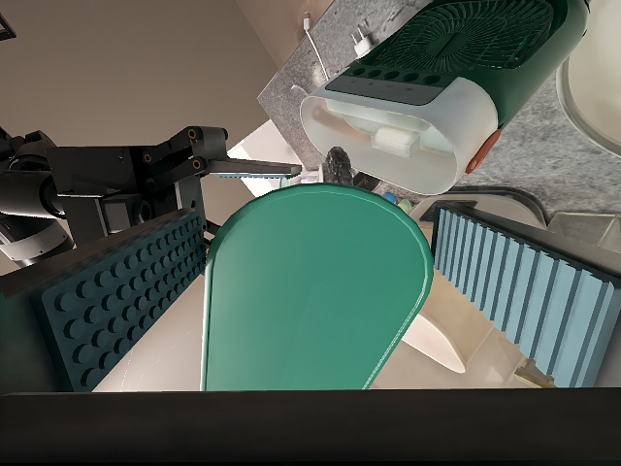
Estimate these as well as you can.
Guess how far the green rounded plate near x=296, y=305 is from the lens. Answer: 111 millimeters.
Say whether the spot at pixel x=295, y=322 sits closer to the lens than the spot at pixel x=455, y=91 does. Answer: Yes.
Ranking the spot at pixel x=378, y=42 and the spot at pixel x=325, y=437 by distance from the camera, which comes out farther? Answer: The spot at pixel x=378, y=42.
